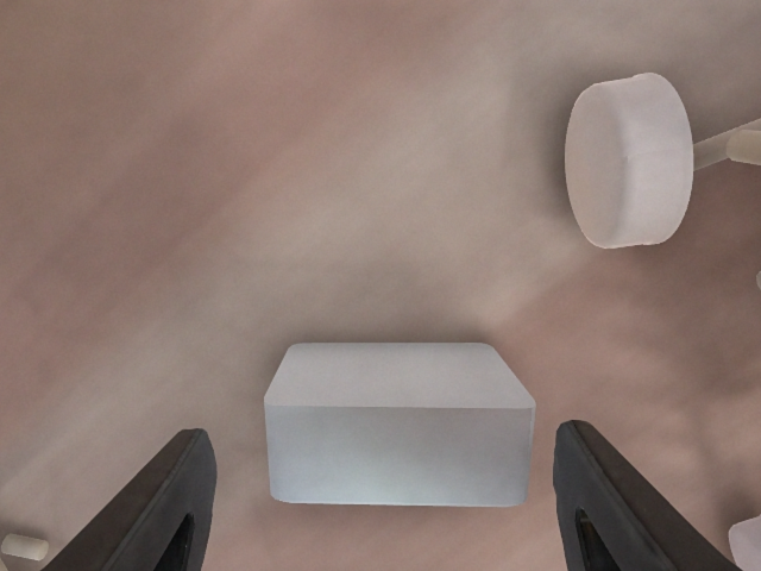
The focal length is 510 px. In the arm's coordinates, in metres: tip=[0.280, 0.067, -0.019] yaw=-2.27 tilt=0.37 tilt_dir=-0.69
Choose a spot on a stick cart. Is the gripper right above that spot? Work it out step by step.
Stick cart: pixel (629, 119)
Going straight down, the gripper lands at: (381, 383)
Offset right in the image ≈ 0.040 m
Offset up in the image ≈ 0.061 m
Image right, in the arm's axes = (cos(yaw), sin(yaw)) = (cos(-2.27), sin(-2.27)) = (-0.644, -0.765)
Image up, in the arm's axes = (-sin(yaw), cos(yaw)) = (0.765, -0.644)
Move = offset right × image right + offset up × image up = 0.040 × (-0.644, -0.765) + 0.061 × (0.765, -0.644) = (0.021, -0.070) m
New position = tip + move = (0.280, 0.067) + (0.021, -0.070) = (0.301, -0.003) m
Length of the move = √(0.021² + (-0.070)²) = 0.073 m
Lined up (within 0.02 m)? 0.073 ≥ 0.02, so no
